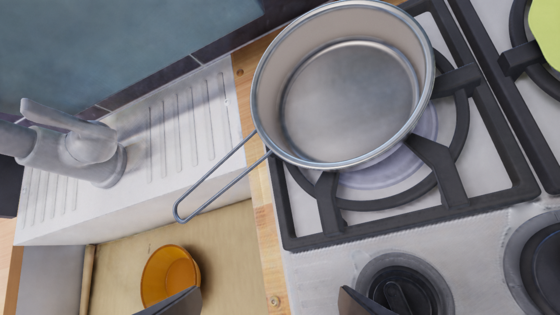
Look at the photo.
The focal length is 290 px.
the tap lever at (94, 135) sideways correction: 14.7 cm to the left
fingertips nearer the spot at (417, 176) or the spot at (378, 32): the spot at (417, 176)
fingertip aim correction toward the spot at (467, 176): 10.5 cm to the right and 2.1 cm up
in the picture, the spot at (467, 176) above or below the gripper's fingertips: above
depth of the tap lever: 23.9 cm
